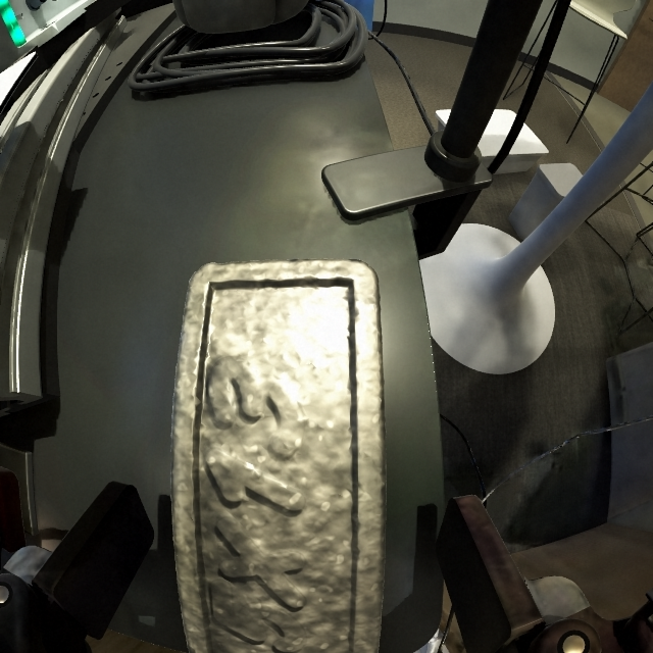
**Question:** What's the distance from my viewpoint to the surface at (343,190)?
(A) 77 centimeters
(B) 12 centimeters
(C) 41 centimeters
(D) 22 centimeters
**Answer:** (B)

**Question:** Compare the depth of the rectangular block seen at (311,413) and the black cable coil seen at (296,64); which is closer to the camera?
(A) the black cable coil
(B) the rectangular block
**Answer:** (B)

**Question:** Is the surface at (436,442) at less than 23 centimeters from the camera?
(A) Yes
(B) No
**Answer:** (A)

